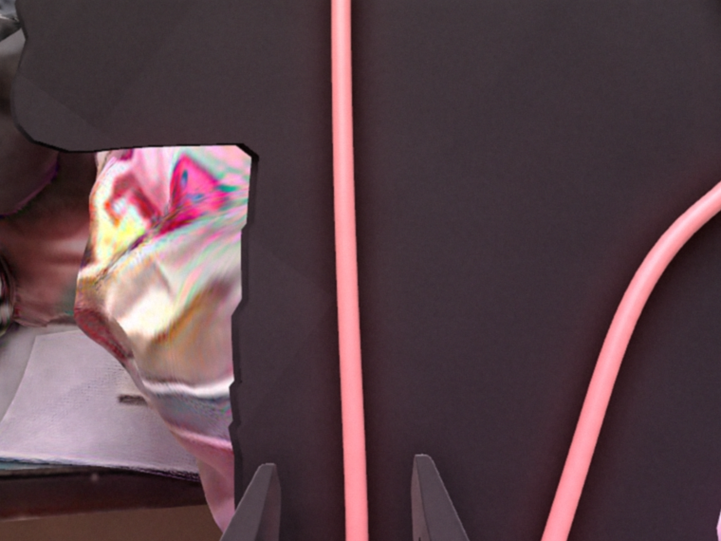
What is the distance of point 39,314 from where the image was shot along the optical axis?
424mm

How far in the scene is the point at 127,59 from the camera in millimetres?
155

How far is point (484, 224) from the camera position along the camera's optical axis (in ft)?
0.457

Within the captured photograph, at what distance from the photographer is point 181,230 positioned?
0.226 meters

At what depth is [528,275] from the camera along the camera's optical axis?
0.451 feet

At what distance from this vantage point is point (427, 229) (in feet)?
0.456

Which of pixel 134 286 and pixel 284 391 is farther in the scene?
pixel 134 286

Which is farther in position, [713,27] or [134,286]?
[134,286]

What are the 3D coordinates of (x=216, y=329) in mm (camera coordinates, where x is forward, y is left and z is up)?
(207, 58, -24)

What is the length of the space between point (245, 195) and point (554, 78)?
14.0 centimetres

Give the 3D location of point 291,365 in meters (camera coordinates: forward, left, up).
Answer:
(0.135, 0.018, -0.025)

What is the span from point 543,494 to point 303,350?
0.071m

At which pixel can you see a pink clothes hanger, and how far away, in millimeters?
(357, 446), 124 millimeters

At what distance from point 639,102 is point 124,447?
1.384 feet

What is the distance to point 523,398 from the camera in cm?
13.3

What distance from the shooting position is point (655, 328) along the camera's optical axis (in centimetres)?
13.6

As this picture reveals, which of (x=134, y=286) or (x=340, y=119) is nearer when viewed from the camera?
(x=340, y=119)

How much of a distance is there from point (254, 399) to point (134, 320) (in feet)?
0.456
